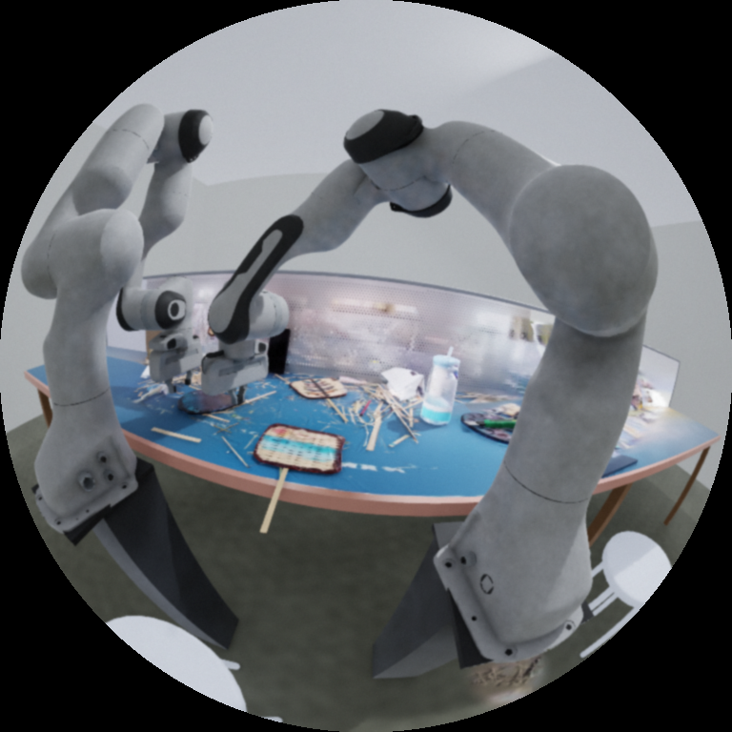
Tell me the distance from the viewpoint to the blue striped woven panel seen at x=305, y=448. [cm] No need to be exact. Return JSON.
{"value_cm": 44}
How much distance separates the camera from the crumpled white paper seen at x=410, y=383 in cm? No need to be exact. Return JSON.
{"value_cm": 80}
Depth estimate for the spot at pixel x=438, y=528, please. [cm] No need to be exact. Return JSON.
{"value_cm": 28}
